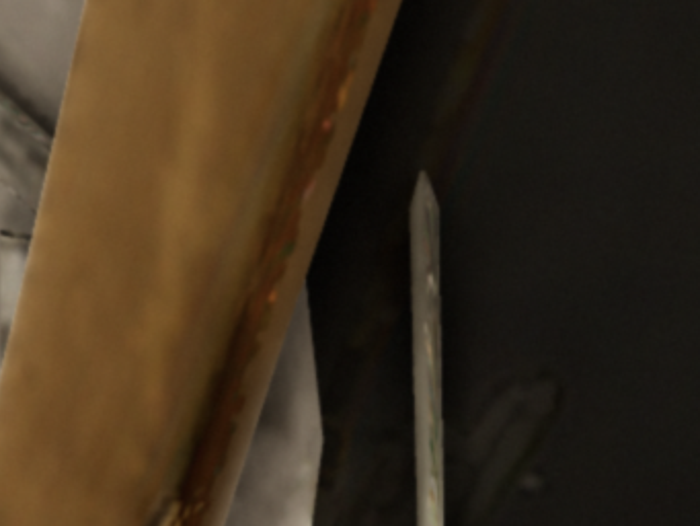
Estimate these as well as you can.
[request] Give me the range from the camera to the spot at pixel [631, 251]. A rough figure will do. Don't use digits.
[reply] eight centimetres
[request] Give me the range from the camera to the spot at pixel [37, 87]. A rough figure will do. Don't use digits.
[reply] nine centimetres
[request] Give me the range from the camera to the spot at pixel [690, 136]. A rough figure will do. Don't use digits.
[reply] eight centimetres
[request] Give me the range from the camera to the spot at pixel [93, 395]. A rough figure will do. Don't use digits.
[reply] seven centimetres
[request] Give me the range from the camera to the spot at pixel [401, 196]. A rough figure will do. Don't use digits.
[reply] nine centimetres
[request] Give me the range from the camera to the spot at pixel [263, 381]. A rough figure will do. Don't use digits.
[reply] seven centimetres
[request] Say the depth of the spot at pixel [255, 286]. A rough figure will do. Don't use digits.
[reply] seven centimetres
